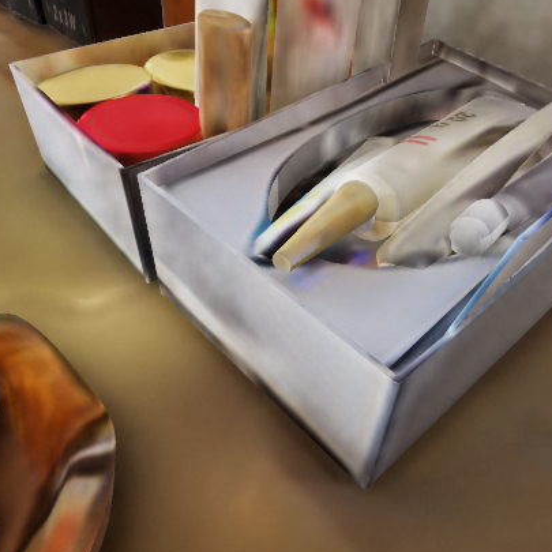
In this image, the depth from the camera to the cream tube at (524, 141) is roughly 193 mm.
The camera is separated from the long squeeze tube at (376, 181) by 168 mm.
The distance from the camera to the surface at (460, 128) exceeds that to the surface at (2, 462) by 51 mm.
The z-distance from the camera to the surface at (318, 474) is 166 mm.
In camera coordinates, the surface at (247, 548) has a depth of 149 mm.
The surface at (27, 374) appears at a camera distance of 163 mm.
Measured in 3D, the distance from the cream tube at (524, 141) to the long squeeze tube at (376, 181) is 71 mm.
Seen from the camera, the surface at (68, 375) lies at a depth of 164 mm.
